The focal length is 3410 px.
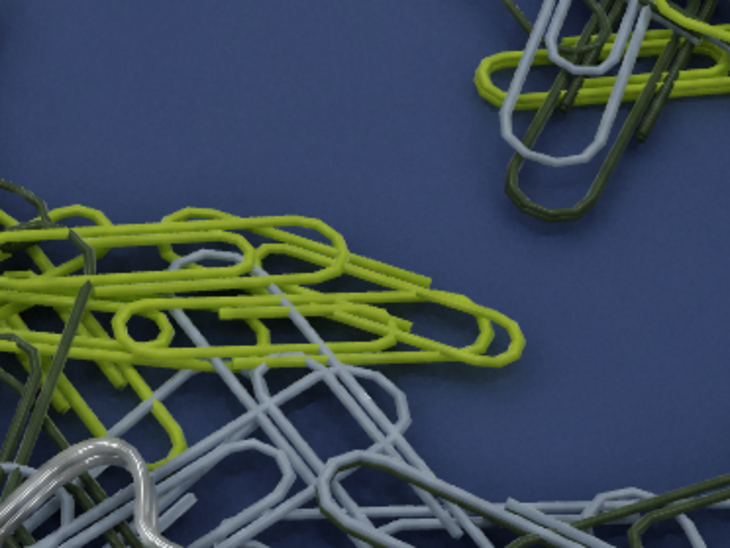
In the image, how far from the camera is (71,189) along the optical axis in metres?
0.277

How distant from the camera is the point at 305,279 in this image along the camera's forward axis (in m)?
0.270

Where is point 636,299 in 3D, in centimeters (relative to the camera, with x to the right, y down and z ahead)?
(2.2, 0.2, 27.8)

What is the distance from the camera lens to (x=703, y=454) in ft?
0.878

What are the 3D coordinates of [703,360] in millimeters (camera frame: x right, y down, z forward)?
(27, 7, 274)

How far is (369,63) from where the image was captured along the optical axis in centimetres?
29.3

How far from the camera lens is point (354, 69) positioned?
29.2 cm

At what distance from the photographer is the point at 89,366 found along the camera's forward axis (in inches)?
10.42

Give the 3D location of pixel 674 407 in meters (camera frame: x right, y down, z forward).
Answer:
(0.024, 0.010, 0.270)

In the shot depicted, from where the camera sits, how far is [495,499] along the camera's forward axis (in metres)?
0.261

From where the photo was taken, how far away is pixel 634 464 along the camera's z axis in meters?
0.266

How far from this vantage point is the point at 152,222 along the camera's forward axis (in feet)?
0.906

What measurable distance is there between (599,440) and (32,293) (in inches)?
1.79
